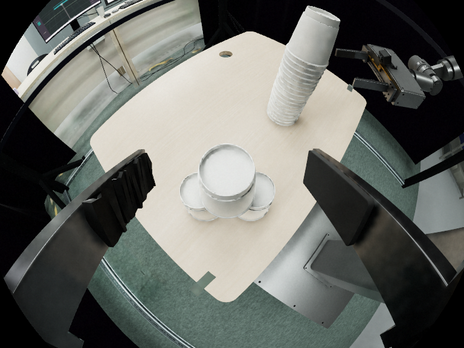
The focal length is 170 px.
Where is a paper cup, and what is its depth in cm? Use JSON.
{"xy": [221, 185], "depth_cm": 17.8}
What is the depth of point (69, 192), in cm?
106.7
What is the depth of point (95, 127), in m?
1.283
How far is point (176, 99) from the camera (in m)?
0.443
